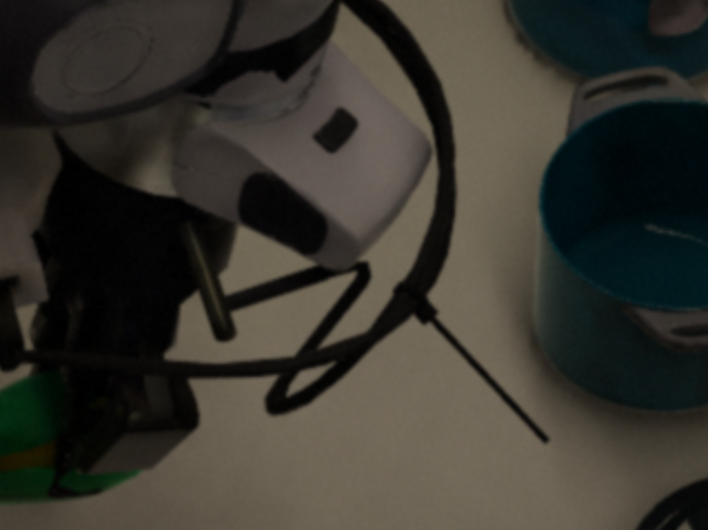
the teal pot at column 649, row 180 depth from viewpoint - 4.2 feet
point column 16, row 100 depth value - 2.8 feet
point column 305, row 475 distance from viewpoint - 4.0 feet
camera-to-point column 611, row 342 distance - 4.0 feet
distance camera to point column 473, row 149 - 4.4 feet
3D distance between point column 16, row 100 and the teal pot at column 649, row 180 - 1.6 feet
range to point column 609, row 134 - 4.1 feet
distance camera to point column 520, row 429 - 4.1 feet
